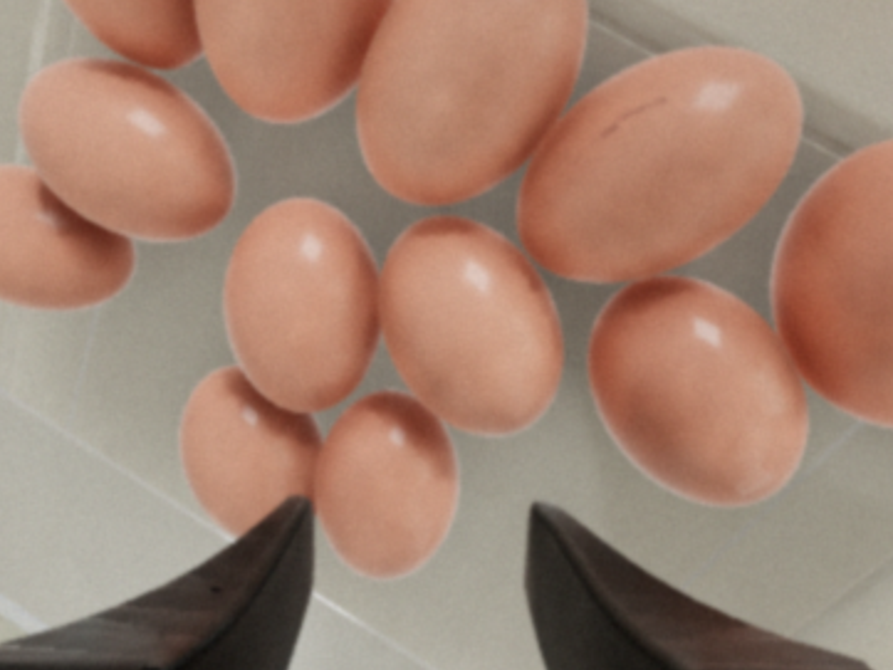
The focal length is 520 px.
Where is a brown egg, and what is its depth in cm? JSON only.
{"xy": [392, 436], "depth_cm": 13.5}
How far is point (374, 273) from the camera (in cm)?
13.5
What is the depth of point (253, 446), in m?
0.14
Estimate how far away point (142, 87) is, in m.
0.12
